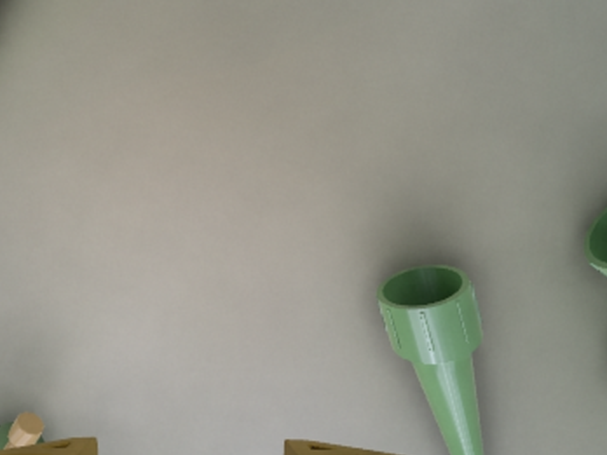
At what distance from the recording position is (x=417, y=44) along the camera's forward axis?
0.648 ft

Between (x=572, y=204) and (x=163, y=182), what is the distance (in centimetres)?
14.4

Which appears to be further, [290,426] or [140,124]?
[290,426]

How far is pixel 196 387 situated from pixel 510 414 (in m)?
0.117

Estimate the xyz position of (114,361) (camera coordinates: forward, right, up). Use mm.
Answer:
(220, -78, -55)

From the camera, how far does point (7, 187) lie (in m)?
0.204

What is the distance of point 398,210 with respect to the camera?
0.210 meters

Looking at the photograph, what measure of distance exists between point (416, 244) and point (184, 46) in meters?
0.111

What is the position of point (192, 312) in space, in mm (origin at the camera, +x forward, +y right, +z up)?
(216, -44, -33)

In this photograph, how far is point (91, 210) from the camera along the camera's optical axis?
20.7 cm

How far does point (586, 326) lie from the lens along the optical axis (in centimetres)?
22.0

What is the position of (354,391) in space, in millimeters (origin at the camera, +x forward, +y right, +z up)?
(224, 17, -62)

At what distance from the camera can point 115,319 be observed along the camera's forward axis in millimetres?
216

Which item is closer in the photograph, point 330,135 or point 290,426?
point 330,135

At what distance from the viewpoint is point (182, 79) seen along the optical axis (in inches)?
7.76

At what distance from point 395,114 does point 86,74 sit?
0.375ft

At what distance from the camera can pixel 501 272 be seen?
0.706 feet

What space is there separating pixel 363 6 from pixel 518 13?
0.165 ft

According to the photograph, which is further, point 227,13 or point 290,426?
point 290,426

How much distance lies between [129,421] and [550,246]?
0.172 metres

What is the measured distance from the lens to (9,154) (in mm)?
201
